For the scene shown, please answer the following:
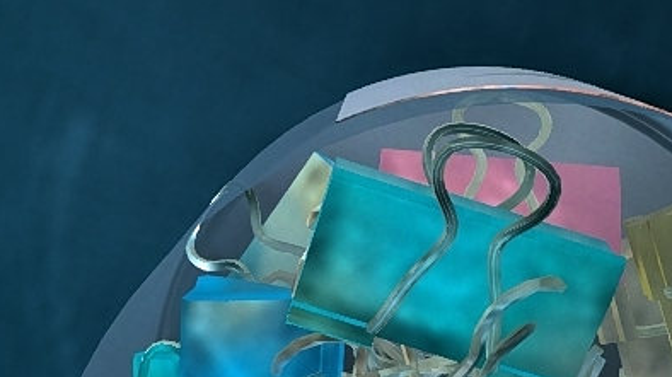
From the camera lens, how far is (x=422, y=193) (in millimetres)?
159

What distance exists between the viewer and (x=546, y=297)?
0.154m

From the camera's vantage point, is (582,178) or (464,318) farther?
(582,178)

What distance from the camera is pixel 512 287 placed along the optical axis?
0.154 m

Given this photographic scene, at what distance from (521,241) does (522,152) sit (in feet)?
0.036

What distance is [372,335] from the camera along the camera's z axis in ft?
0.516

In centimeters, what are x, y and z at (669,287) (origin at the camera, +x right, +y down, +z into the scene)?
(4.0, 1.2, 17.5)

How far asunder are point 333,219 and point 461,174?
45 millimetres

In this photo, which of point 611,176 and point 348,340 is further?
point 611,176

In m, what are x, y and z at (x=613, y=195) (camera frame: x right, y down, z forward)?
(0.037, 0.001, 0.193)

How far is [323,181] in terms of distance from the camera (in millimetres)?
194

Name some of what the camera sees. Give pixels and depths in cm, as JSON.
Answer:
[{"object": "teal binder clip", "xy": [437, 284], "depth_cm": 15.5}]

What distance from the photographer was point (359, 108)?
0.159 metres

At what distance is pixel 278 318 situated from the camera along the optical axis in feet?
0.548

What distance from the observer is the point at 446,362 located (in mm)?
167

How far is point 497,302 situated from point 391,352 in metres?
0.027

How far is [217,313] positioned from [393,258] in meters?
0.023
